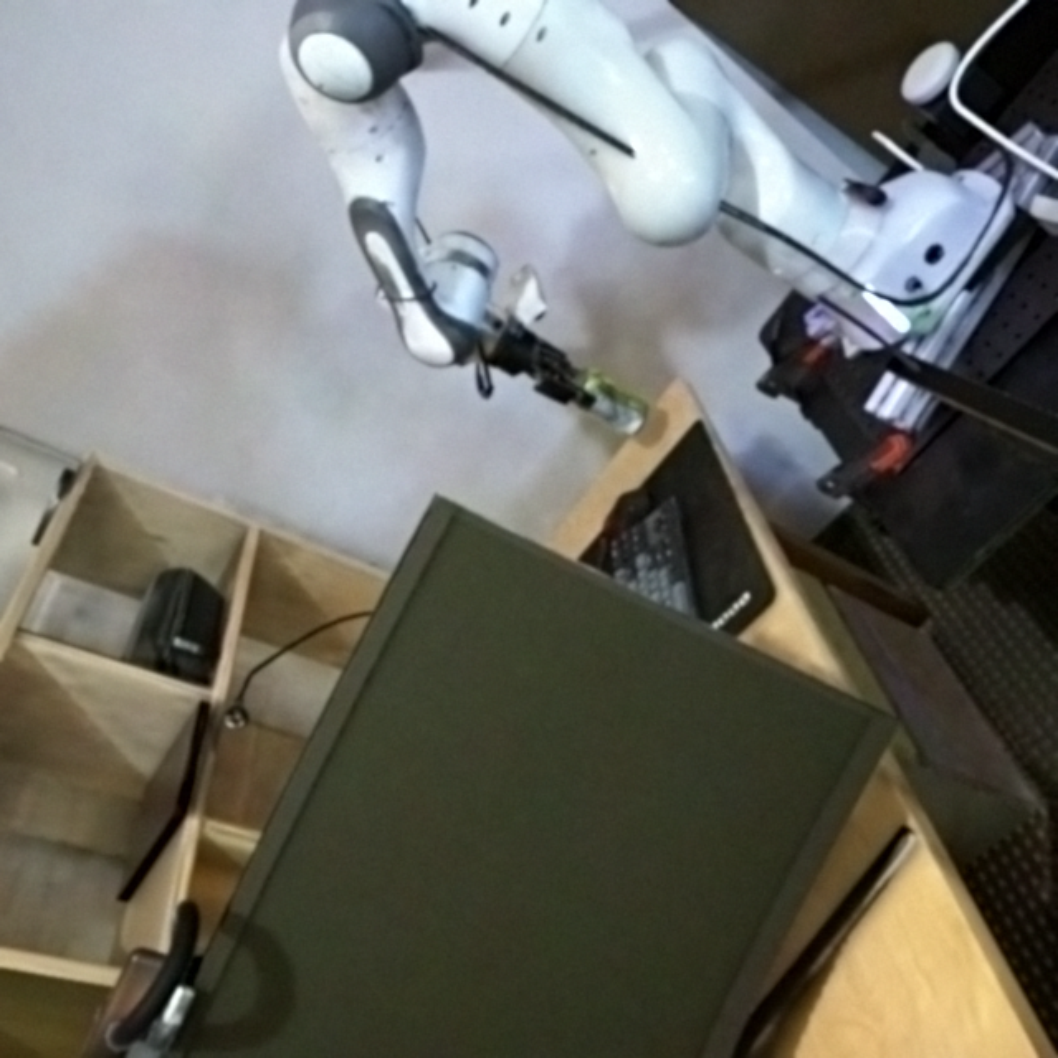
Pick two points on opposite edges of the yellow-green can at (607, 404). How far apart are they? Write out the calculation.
Actual size ~ 6.2 cm
Edges: (598, 421), (619, 385)
Apparent size = sqrt((619 - 598)**2 + (421 - 385)**2) = 42 px
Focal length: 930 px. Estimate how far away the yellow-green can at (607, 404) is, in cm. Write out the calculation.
Depth = focal length * actual size / apparent size = 930 * 6.2 / 42 = 137.3 cm
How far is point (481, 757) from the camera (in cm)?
66.3
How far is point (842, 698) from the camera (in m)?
0.727
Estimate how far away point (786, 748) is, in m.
0.724
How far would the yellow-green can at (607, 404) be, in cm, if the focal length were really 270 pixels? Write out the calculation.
Depth = focal length * actual size / apparent size = 270 * 6.2 / 42 = 39.9 cm
